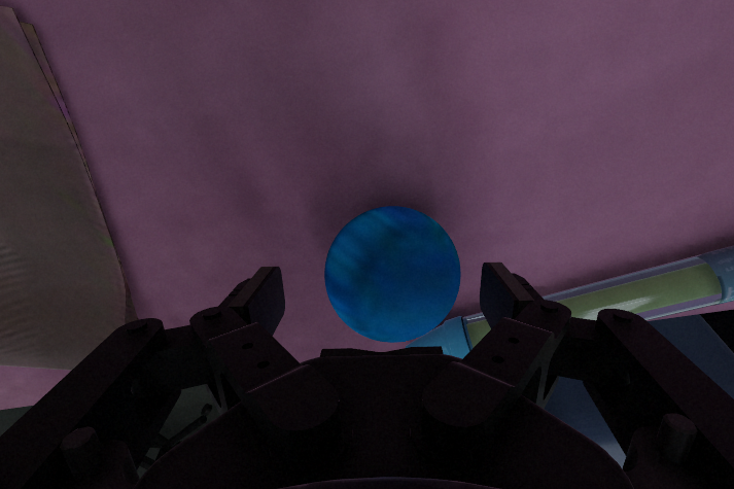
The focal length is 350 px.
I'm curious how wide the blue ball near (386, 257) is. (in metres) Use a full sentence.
The width of the blue ball near (386, 257) is 0.059 metres.
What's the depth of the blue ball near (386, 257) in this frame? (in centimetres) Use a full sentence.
The blue ball near (386, 257) sits 13.7 centimetres from the camera.
